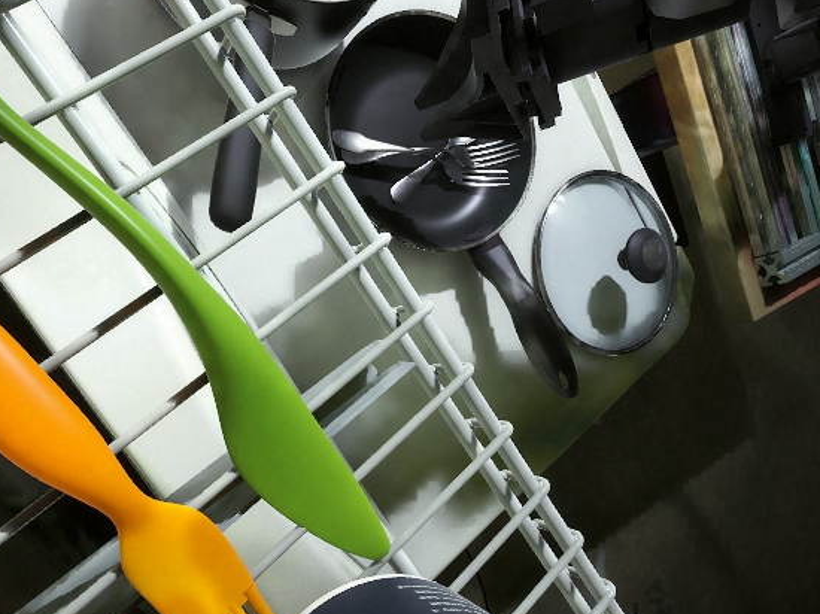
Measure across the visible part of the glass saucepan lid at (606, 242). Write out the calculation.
Physical size: about 18.8 cm
Edge pixels: (606, 170), (606, 354)
Size in pixels = 354 - 170 = 184 px
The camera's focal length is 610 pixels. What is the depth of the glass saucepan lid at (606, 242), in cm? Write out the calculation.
Distance = focal length * physical size / size in pixels = 610 * 18.8 / 184 = 62.3 cm
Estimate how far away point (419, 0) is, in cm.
55.4
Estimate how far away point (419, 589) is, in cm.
16.7
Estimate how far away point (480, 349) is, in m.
0.566
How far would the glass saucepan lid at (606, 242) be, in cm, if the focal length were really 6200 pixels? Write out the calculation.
Distance = focal length * physical size / size in pixels = 6200 * 18.8 / 184 = 633.5 cm
